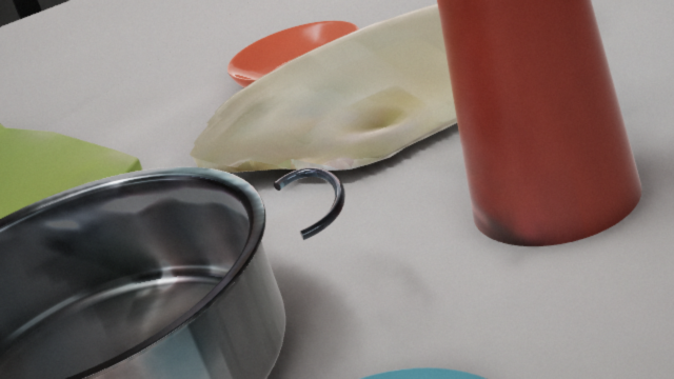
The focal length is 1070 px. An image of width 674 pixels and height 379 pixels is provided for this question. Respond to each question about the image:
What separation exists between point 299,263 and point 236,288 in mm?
59

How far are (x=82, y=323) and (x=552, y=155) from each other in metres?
0.13

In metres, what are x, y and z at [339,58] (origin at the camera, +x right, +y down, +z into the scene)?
(0.001, -0.046, 0.378)

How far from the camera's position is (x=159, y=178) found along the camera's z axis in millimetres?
284

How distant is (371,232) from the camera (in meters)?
0.29

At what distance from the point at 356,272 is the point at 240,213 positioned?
0.114 feet

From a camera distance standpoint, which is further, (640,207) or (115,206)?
(115,206)

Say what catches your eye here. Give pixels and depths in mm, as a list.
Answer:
- red tapered container (542, 88): 247 mm

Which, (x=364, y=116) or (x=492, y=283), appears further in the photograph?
(x=364, y=116)

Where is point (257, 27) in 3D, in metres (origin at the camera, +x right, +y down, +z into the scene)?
(-0.036, -0.073, 0.488)

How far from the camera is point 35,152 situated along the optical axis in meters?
0.40

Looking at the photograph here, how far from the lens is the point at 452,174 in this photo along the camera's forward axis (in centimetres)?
31.0

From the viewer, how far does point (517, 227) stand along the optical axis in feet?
0.87

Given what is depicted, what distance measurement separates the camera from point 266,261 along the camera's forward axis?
253mm

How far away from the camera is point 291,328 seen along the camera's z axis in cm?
26.2

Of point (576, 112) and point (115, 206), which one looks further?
point (115, 206)

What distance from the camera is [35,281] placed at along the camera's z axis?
11.51 inches

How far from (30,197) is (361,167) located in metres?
0.12
